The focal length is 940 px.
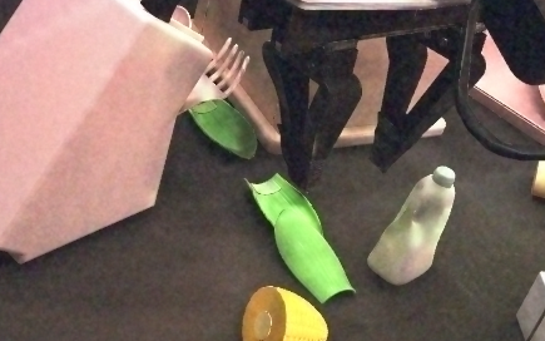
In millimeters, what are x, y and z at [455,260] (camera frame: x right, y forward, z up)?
(112, 576, -55)

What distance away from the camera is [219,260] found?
52.3cm

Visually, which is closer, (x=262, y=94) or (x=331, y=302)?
(x=331, y=302)

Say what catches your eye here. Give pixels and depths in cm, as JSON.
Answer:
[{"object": "knife block", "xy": [73, 87], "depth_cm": 44.9}, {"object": "white bottle", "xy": [425, 213], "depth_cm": 52.5}, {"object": "toy fork", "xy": [199, 95], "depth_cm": 51.6}, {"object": "husk leaf", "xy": [305, 255], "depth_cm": 52.7}]

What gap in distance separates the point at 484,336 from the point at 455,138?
0.652 feet

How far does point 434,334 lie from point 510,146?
22.0cm

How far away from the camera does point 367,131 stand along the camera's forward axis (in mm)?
643

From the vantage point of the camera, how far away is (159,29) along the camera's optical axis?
449 mm

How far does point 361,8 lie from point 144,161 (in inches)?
6.41

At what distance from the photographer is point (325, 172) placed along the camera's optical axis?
2.014ft

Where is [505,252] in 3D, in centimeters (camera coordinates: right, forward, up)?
(14.8, 59.5, -5.2)

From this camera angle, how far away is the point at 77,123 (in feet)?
1.460

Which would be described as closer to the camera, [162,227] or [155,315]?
[155,315]

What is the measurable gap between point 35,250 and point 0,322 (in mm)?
44

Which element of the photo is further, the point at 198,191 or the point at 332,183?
the point at 332,183

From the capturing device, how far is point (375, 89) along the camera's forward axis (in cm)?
62.7

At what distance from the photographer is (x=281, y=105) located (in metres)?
0.461

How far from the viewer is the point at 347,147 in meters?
0.644
